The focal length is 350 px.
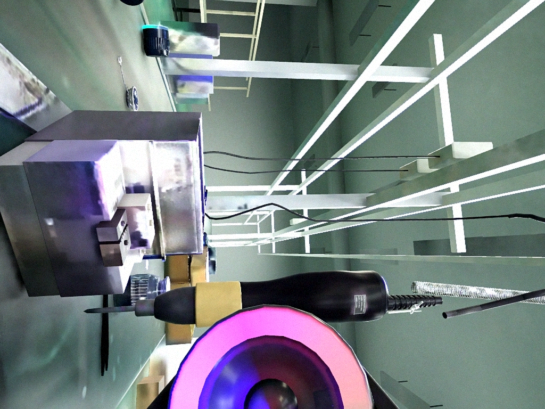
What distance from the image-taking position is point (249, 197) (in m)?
1.051

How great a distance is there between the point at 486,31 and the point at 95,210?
3.547 feet

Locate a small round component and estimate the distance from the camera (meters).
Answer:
(131, 92), 0.651 meters

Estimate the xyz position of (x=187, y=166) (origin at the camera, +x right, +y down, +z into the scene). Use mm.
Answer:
(-78, -35, 323)

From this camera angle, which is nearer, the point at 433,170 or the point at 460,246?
the point at 433,170

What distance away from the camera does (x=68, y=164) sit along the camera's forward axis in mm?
251

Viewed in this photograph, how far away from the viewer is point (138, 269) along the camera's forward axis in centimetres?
71.2

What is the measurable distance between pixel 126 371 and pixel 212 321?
1.476ft

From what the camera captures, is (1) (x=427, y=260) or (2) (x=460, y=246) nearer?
(2) (x=460, y=246)

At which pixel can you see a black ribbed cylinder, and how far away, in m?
(155, 33), 0.799 m

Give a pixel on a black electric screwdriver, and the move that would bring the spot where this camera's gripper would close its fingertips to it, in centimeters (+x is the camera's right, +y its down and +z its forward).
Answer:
(336, 292), offset (5.1, 0.7, 15.3)

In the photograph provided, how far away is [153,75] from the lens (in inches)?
37.41

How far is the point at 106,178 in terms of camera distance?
0.877ft

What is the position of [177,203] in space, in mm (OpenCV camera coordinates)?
(-91, -1, 338)

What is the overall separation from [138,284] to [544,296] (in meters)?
0.516

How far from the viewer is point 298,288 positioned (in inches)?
10.92

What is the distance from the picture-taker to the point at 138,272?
2.335 feet

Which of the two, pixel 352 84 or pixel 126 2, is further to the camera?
pixel 352 84

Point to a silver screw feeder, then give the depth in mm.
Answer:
(118, 171), 301 mm

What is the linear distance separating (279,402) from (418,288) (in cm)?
23.8

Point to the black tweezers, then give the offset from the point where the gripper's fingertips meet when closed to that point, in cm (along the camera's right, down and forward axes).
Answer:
(104, 320), offset (-23.3, 9.9, 36.4)

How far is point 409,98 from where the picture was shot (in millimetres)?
1324
